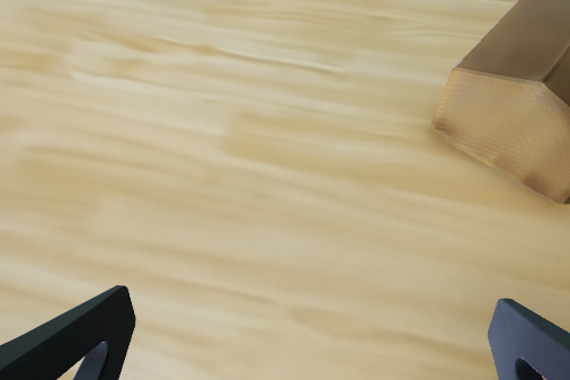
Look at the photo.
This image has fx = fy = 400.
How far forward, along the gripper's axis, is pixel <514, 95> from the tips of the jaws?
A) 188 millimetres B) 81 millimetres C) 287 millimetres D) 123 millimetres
D
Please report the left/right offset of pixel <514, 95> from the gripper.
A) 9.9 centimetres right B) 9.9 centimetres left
A
